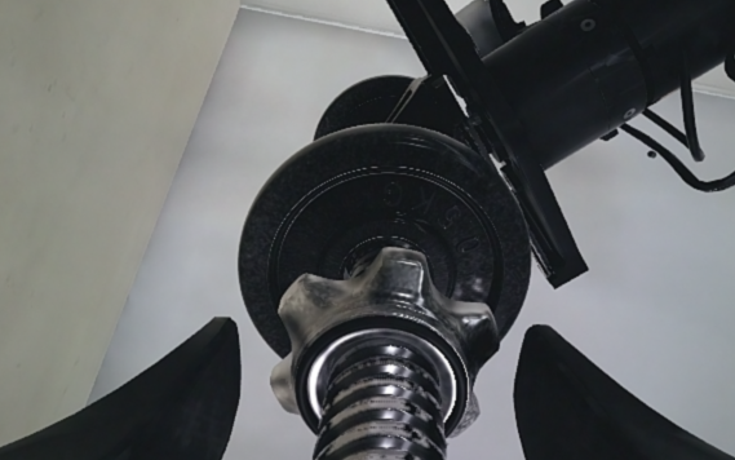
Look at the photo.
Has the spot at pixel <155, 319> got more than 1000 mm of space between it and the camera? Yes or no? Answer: No
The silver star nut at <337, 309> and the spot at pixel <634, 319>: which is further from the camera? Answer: spot at pixel <634, 319>
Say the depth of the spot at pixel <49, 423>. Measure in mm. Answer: 498
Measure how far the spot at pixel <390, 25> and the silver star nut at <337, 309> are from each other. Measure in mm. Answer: 881
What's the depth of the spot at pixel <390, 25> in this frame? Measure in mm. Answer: 906
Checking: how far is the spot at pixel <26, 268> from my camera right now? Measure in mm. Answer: 424
